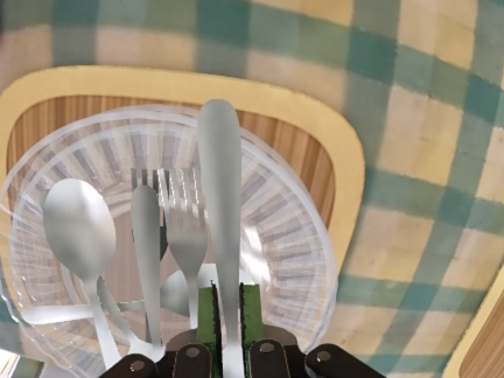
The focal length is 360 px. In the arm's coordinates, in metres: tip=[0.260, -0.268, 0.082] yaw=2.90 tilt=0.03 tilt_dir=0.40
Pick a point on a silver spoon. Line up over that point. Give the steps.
Silver spoon: pixel (79, 236)
Going straight down, the gripper lands at: (231, 236)
Offset right in the image ≈ -0.078 m
Offset up in the image ≈ 0.021 m
Image right, in the arm's axes = (cos(yaw), sin(yaw)) = (cos(2.90), sin(2.90)) = (-0.971, 0.239)
Image up, in the arm's axes = (-sin(yaw), cos(yaw)) = (-0.239, -0.971)
Move = offset right * image right + offset up * image up = -0.078 * (-0.971, 0.239) + 0.021 * (-0.239, -0.971) = (0.071, -0.039) m
New position = tip + move = (0.260, -0.268) + (0.071, -0.039) = (0.331, -0.307) m
Length of the move = sqrt(0.071^2 + (-0.039)^2) = 0.081 m
Lined up to begin with (within 0.02 m)? 0.081 >= 0.02, so no
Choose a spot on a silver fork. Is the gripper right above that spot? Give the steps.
Silver fork: pixel (180, 239)
Going straight down, the gripper lands at: (231, 236)
Offset right in the image ≈ -0.026 m
Offset up in the image ≈ 0.012 m
Image right, in the arm's axes = (cos(yaw), sin(yaw)) = (cos(2.90), sin(2.90)) = (-0.971, 0.239)
Image up, in the arm's axes = (-sin(yaw), cos(yaw)) = (-0.239, -0.971)
Move = offset right * image right + offset up * image up = -0.026 * (-0.971, 0.239) + 0.012 * (-0.239, -0.971) = (0.022, -0.018) m
New position = tip + move = (0.260, -0.268) + (0.022, -0.018) = (0.282, -0.286) m
Length of the move = sqrt(0.022^2 + (-0.018)^2) = 0.028 m
Lined up (within 0.02 m)? 0.028 >= 0.02, so no
